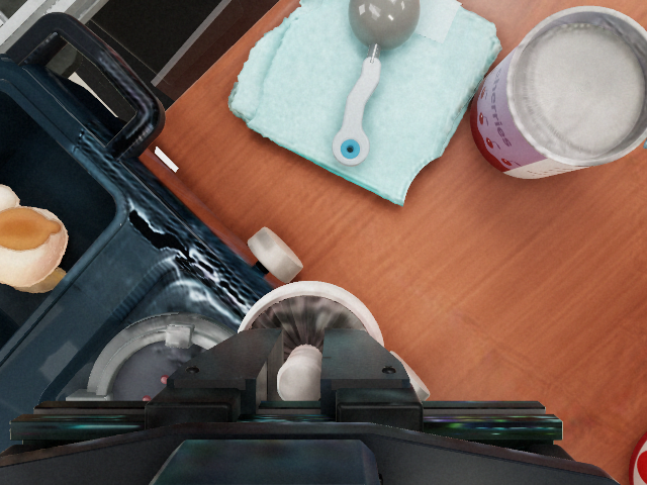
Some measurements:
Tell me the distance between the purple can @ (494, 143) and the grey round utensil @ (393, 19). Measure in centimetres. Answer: 7.6 centimetres
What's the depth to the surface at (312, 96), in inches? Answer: 9.2 inches
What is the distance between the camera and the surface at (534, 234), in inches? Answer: 9.5 inches
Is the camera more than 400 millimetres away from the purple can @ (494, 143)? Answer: nope
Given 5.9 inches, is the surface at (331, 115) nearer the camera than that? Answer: nope
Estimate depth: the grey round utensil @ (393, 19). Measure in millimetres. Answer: 211 millimetres
